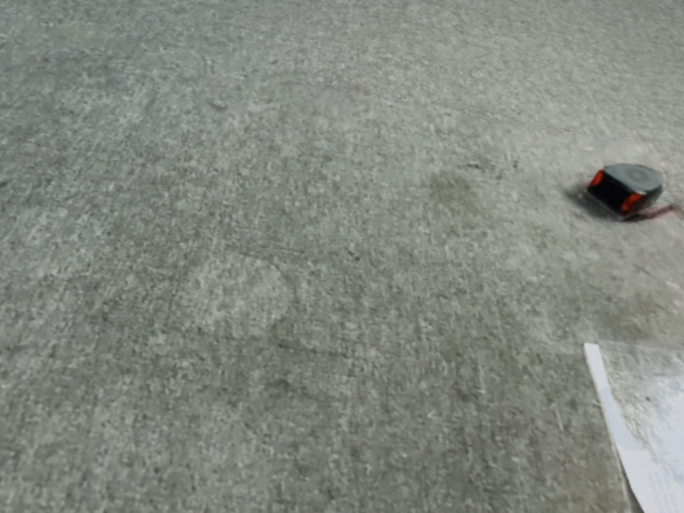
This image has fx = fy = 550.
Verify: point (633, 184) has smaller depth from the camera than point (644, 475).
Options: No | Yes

No

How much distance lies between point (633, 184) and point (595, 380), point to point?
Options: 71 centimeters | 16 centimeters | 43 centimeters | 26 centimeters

26 centimeters

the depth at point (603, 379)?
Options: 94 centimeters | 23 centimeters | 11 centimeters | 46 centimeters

46 centimeters

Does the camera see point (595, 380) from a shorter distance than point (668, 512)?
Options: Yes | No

No

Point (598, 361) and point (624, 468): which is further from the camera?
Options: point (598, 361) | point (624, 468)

point (598, 361)

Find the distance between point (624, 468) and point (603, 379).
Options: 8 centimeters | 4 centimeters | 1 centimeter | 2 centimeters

8 centimeters

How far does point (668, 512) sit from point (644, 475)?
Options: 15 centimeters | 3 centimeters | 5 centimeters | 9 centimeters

3 centimeters

